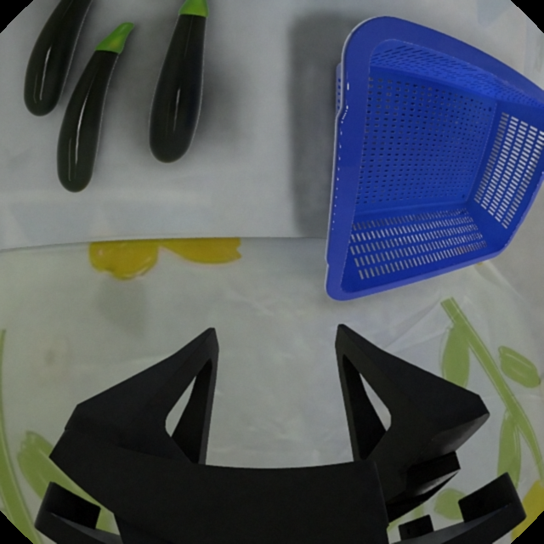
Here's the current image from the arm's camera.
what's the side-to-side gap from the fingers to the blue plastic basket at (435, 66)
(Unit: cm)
right 14.6 cm
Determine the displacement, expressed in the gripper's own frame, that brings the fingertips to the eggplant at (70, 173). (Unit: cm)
left 19.0 cm, up 8.7 cm, forward 9.9 cm
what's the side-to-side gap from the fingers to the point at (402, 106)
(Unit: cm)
right 14.7 cm
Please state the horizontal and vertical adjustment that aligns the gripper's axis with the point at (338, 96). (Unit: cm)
right 6.1 cm, up 14.3 cm
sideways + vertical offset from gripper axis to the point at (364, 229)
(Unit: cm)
right 12.1 cm, down 1.2 cm
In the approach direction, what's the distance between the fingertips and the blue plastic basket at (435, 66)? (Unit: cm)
11.6 cm
